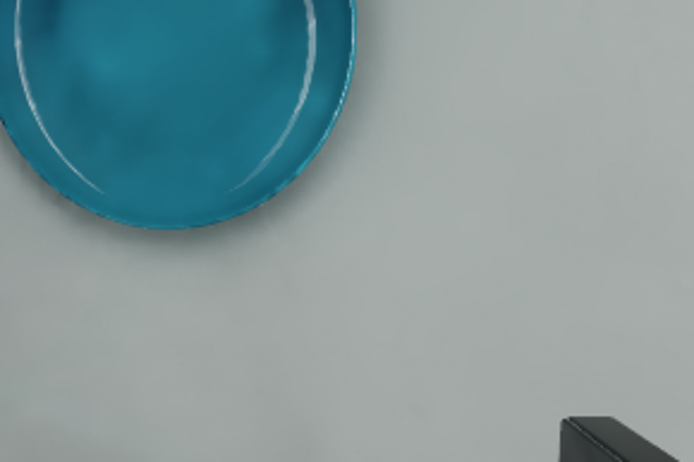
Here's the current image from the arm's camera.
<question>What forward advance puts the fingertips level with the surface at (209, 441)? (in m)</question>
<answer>about 0.117 m</answer>
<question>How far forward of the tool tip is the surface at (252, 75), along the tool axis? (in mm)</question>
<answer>about 106 mm</answer>
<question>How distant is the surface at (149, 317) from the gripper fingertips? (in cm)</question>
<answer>about 12.2 cm</answer>
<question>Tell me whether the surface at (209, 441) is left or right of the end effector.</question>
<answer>left</answer>
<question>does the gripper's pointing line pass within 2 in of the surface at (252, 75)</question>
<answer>no</answer>
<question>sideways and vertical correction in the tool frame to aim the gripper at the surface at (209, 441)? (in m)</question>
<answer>left: 0.015 m; down: 0.035 m</answer>
